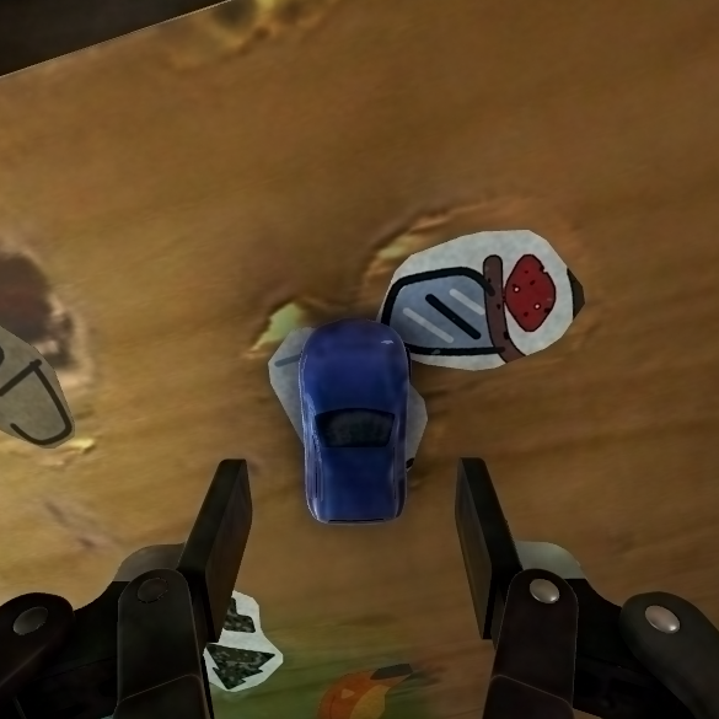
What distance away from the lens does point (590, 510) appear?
0.601 ft

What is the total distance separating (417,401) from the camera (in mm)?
163

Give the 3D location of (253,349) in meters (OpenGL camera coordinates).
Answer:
(-0.032, 0.003, -0.155)

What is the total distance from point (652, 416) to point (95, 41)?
1.14 meters

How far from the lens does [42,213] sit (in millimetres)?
136

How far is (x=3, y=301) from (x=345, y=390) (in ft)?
0.34

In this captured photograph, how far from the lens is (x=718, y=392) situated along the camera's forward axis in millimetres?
161

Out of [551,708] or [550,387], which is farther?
[550,387]

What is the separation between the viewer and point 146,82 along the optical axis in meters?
0.12

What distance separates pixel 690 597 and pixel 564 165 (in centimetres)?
18.1

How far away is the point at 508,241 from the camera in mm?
139

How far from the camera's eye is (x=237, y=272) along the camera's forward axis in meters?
0.14

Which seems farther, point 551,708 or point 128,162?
point 128,162

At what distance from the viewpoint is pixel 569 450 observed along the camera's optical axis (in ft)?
0.56

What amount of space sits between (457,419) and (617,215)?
0.07 metres

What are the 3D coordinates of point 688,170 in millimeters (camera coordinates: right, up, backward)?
(86, 49, -131)

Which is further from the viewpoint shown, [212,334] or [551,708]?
[212,334]
